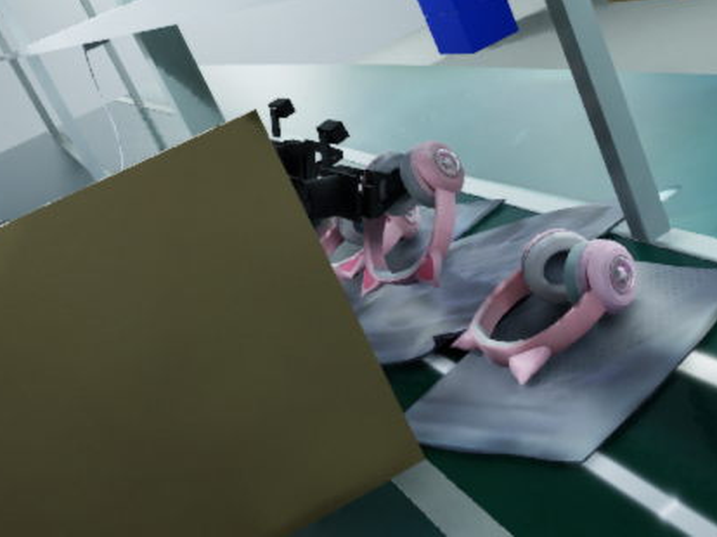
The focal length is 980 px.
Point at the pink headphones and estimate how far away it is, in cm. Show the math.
Location: (432, 167)
Edge pixels: (410, 285), (416, 145)
Size in pixels = √((416 − 410)² + (285 − 145)²) = 140 px
Real size ≈ 18.9 cm
Depth = focal length × real size / size in pixels = 980 × 18.9 / 140 = 132.3 cm
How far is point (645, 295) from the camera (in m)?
1.141
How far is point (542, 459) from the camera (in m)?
0.928
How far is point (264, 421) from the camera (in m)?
0.951
